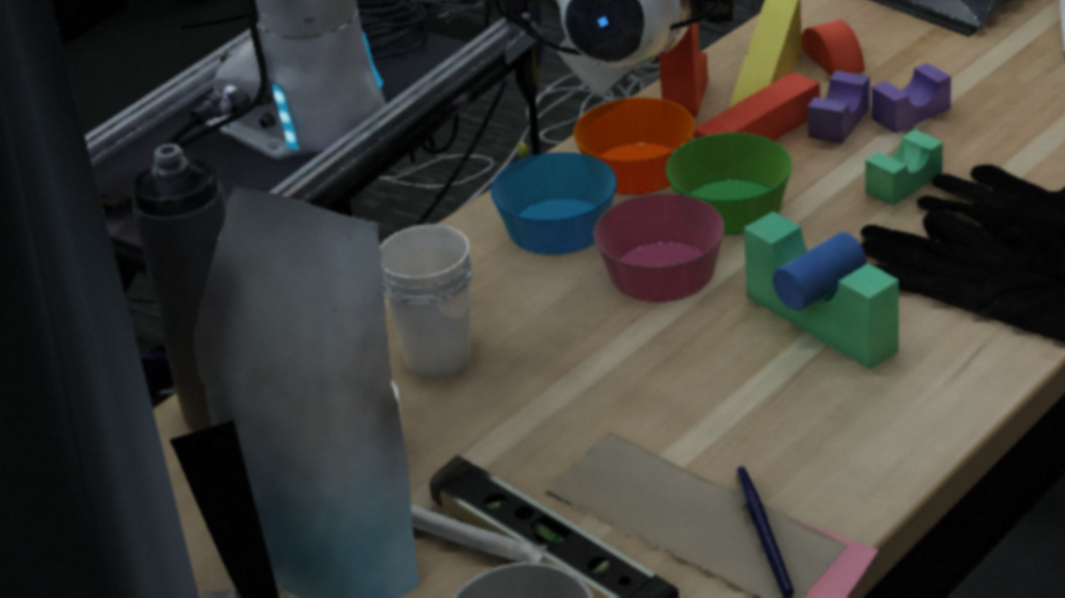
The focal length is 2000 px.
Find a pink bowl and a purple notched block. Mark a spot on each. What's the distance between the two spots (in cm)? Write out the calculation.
Pink bowl: pixel (684, 241), depth ≈ 187.2 cm
Purple notched block: pixel (889, 113), depth ≈ 201.5 cm
Offset in the image plane ≈ 24.1 cm
Depth offset = 201.5 − 187.2 = 14.3 cm
Total distance = √(offset in the image plane² + depth offset²) = √(24.1² + 14.3²) = 28.0 cm
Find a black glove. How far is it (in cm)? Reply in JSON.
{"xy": [1042, 237], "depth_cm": 182.7}
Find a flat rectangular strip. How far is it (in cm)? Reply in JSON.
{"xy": [708, 519], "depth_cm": 154.9}
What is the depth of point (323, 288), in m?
1.421
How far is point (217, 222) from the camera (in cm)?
158.4
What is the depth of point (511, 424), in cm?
166.8
